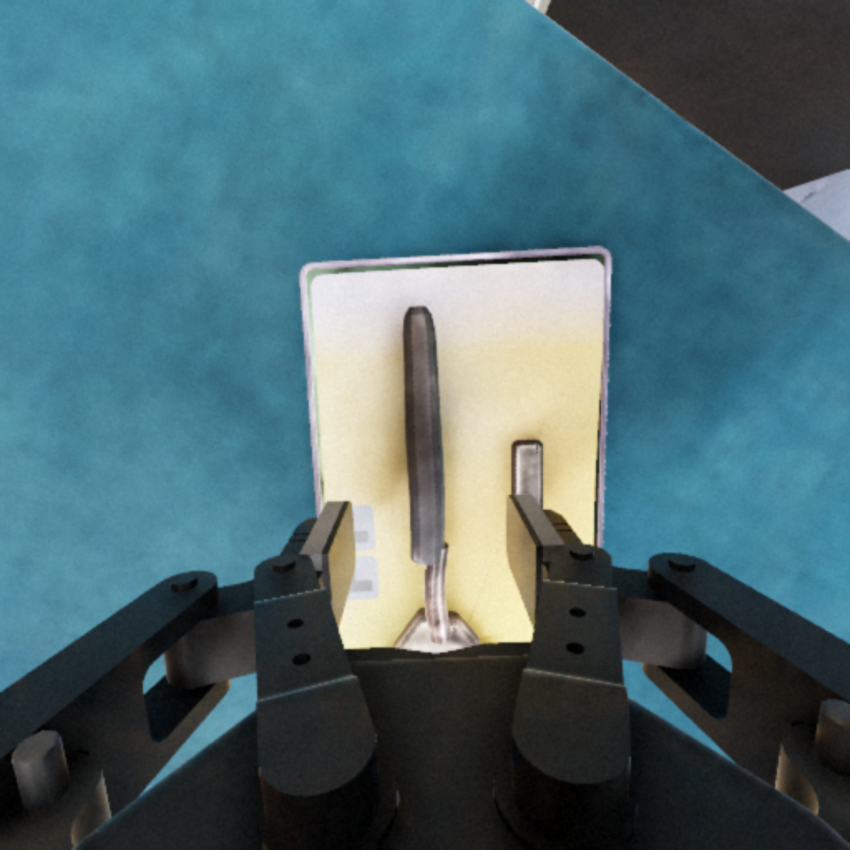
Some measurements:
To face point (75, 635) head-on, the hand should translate 12.7 centimetres to the left and 5.0 centimetres down.
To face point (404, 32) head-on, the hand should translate 0.7 centimetres to the left and 14.1 centimetres up.
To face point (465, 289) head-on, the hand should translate 1.1 centimetres to the right and 7.0 centimetres up.
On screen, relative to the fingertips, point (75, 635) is lower.
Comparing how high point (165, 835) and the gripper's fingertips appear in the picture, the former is lower.
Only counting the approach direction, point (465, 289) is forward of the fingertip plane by 2.4 centimetres.
